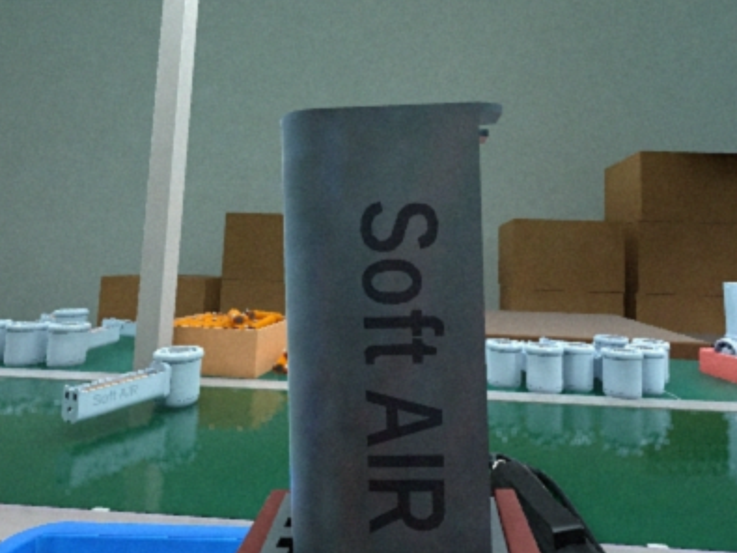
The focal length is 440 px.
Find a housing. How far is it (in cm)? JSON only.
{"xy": [361, 256], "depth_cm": 6.3}
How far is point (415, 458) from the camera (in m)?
0.06
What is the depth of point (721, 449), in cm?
46.0
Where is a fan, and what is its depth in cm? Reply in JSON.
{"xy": [120, 393], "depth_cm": 47.5}
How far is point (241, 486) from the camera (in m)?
0.35
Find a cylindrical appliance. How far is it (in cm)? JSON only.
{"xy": [540, 380], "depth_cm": 63.2}
